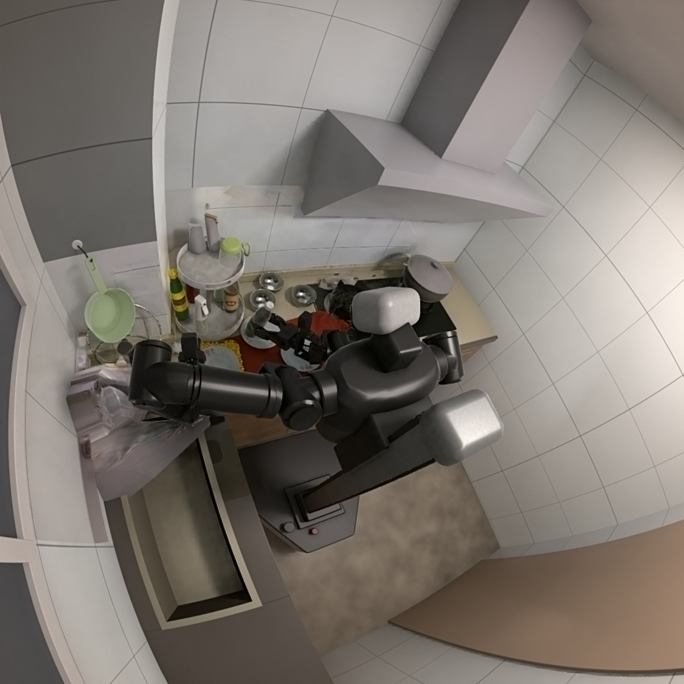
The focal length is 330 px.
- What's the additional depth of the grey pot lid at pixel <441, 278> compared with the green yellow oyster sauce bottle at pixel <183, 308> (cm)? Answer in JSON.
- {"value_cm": 40.0}
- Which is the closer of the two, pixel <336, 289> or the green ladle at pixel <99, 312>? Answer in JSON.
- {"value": "green ladle at pixel <99, 312>"}
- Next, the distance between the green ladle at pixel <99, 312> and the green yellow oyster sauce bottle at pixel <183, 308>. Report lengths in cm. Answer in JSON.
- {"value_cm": 36.1}
